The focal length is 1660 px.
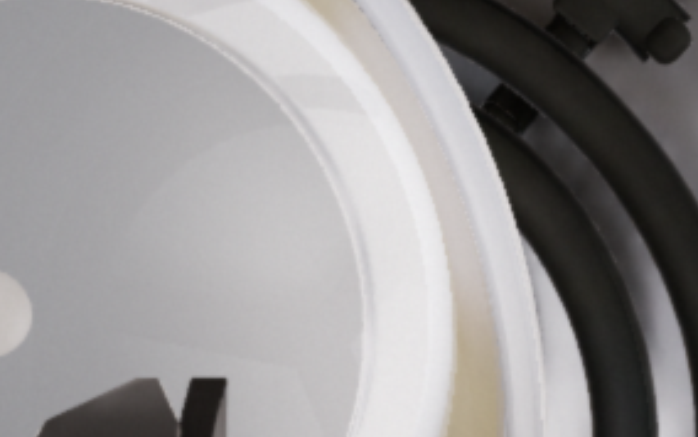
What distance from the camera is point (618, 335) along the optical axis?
0.163 meters

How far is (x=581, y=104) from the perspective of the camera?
6.35 inches

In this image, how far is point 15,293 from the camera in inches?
6.67

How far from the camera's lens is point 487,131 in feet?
0.538

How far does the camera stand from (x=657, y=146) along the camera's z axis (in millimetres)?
162

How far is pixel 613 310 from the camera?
0.536 ft
